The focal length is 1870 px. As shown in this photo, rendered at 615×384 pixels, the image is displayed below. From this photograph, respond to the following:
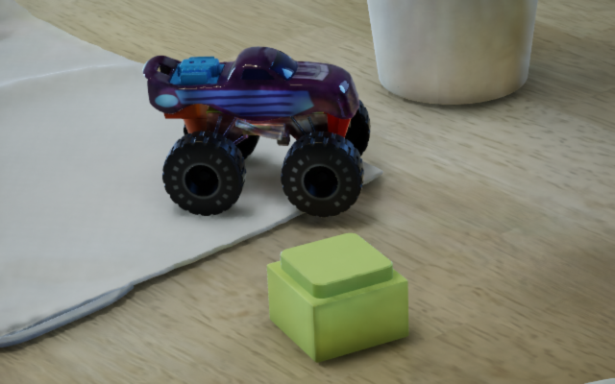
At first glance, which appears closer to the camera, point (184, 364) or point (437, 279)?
point (184, 364)

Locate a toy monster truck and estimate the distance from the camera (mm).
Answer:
(317, 115), 629 mm

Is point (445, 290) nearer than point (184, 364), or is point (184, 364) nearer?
point (184, 364)

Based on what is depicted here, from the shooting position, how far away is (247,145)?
2.212 ft

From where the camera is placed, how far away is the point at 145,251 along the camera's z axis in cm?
60.9

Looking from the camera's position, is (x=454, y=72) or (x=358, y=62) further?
(x=358, y=62)

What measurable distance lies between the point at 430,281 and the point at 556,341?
0.176ft

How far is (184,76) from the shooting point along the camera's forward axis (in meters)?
0.631

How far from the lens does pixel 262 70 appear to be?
625 mm

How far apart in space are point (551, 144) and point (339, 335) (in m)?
0.171

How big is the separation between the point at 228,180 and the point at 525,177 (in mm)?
109

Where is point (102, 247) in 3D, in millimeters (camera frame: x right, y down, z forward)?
(-67, 18, 612)

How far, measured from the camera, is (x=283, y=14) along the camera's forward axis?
825 millimetres

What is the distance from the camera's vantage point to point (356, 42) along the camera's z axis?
79.0 centimetres

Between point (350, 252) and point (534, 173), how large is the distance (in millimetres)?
127

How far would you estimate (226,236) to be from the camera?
619 mm

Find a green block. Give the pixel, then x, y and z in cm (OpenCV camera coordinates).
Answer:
(359, 286), at (1.5, 2.8, 54.5)

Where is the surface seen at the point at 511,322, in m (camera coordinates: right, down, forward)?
(0.062, 0.039, 0.564)

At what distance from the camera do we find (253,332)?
0.565 meters
